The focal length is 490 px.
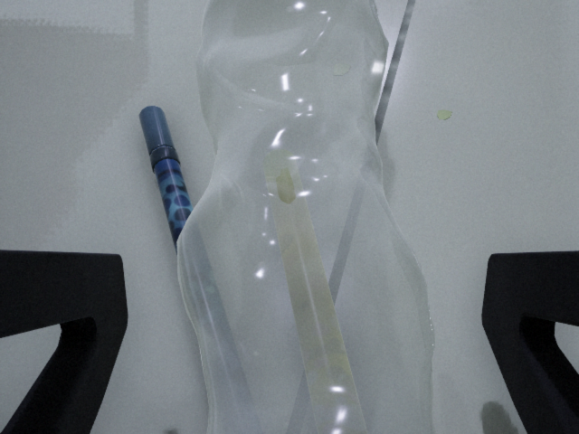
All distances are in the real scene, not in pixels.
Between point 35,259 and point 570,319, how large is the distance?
70 mm

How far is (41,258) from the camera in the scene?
63 mm

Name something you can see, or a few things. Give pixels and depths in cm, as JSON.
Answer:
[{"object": "blue pencil", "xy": [176, 217], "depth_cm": 13.6}]

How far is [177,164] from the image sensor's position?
0.495 feet

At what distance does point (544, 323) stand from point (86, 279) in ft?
0.24

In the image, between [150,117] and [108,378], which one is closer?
[108,378]

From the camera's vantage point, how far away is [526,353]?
0.08 meters

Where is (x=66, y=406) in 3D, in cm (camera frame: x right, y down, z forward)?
(-3.2, 2.7, 7.0)

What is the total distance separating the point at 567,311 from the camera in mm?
66

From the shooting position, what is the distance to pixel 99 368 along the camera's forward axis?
0.08 m

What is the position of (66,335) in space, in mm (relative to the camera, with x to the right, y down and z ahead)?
(-36, 19, 79)

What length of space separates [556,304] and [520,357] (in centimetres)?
1.4

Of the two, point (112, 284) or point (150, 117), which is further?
point (150, 117)

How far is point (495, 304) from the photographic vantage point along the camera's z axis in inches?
3.48

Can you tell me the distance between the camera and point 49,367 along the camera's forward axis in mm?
75

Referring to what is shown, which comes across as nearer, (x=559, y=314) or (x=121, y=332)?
(x=559, y=314)

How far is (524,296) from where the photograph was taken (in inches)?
3.05

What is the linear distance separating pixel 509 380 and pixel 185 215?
3.50 inches
